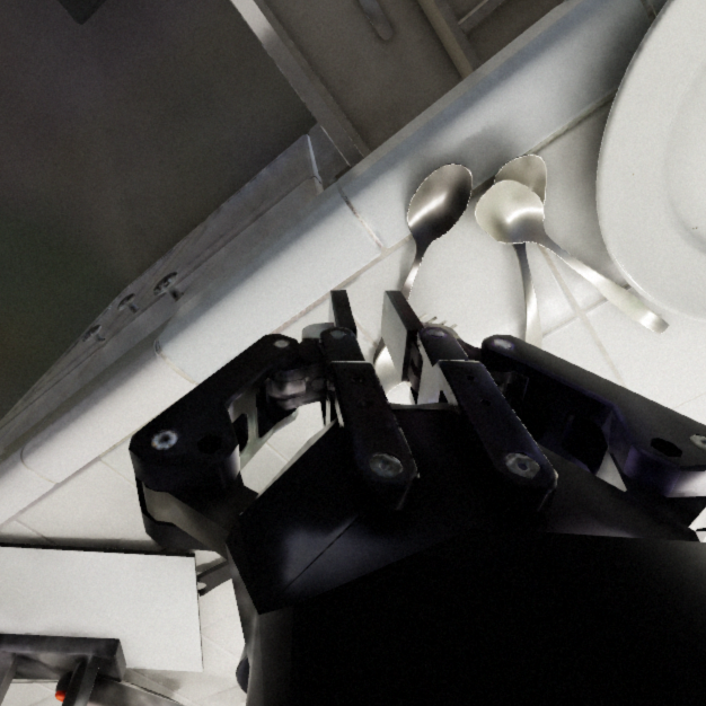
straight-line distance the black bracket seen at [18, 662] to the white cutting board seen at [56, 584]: 12.3 centimeters
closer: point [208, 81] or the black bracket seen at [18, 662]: the black bracket seen at [18, 662]
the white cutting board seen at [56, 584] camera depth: 35.9 centimeters
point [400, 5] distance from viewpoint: 29.4 centimeters
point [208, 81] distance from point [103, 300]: 75.0 centimeters
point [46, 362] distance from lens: 126.3 centimeters
